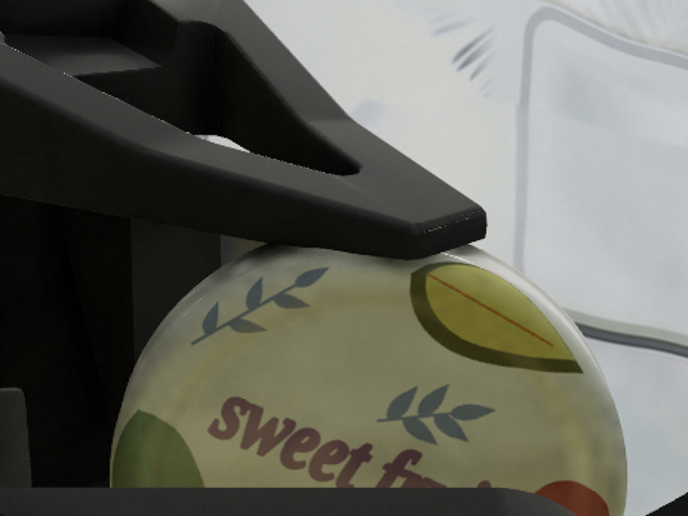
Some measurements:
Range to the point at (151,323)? 184 millimeters from the camera.
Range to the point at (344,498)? 46 millimeters from the camera.
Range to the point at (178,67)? 158 millimeters from the camera.
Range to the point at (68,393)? 201 millimeters from the camera.
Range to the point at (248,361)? 116 millimeters from the camera.
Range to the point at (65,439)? 203 millimeters from the camera.
